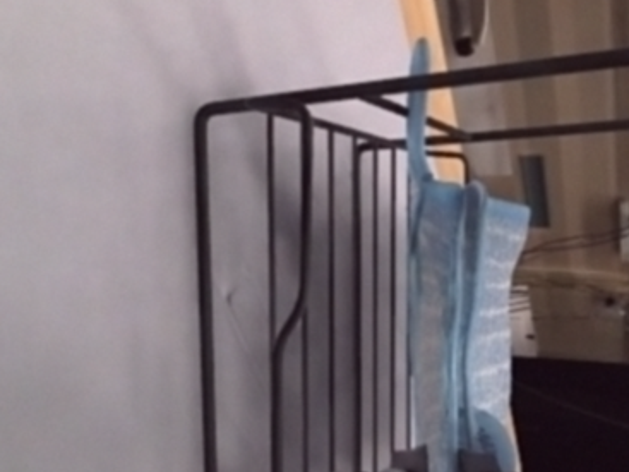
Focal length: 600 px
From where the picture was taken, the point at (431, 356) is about 24.1cm away.
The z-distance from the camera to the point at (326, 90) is 18.7cm.
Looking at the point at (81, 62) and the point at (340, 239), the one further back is the point at (340, 239).
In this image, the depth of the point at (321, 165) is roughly 28.1cm.
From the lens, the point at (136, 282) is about 19.8cm away.
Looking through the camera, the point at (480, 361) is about 24.6cm away.
